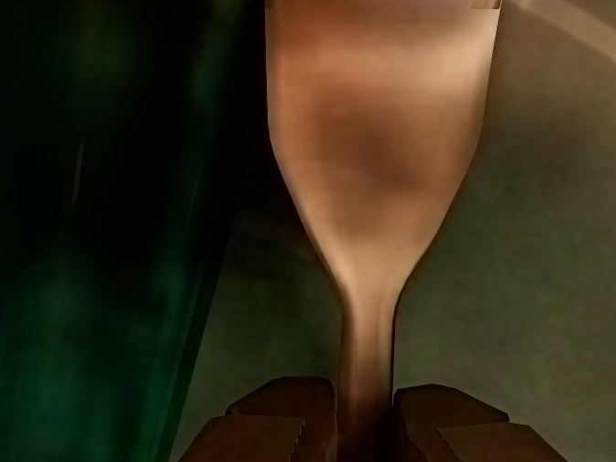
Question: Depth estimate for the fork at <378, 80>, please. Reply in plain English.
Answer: 0.094 m, roughly.

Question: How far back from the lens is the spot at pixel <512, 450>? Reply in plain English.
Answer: Somewhere near 0.100 m.

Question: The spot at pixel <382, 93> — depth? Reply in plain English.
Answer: About 0.095 m from the camera.

